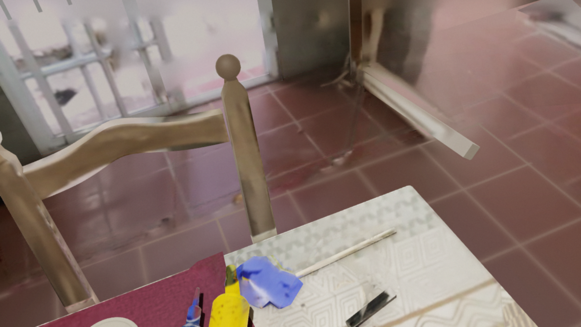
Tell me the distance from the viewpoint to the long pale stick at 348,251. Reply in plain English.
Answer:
Seen from the camera, the long pale stick at 348,251 lies at a depth of 890 mm.
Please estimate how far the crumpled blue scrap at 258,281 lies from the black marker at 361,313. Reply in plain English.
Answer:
The segment joining the crumpled blue scrap at 258,281 and the black marker at 361,313 has a length of 188 mm.
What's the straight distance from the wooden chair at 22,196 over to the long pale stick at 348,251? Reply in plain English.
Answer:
A string stretched from the wooden chair at 22,196 to the long pale stick at 348,251 would measure 568 mm.
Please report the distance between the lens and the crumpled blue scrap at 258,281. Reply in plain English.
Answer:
The distance between the camera and the crumpled blue scrap at 258,281 comes out to 848 mm.
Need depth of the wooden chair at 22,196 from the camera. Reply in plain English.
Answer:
Seen from the camera, the wooden chair at 22,196 lies at a depth of 794 mm.
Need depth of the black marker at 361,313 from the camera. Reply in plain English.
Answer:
Along the camera's viewing axis, the black marker at 361,313 is 784 mm out.
